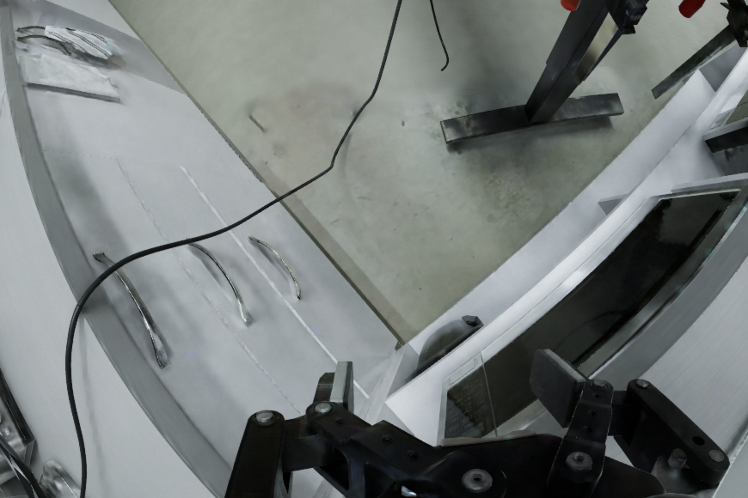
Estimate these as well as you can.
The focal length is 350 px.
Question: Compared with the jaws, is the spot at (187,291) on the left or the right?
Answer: left

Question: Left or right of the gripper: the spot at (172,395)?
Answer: left

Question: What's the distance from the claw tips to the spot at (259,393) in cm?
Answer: around 36.2cm

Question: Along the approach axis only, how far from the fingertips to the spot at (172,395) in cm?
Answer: around 15.0cm

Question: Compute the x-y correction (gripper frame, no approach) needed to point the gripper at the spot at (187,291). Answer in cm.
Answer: 30.2cm left; 4.0cm down

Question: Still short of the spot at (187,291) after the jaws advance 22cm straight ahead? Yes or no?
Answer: yes

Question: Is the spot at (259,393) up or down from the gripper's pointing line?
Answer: down

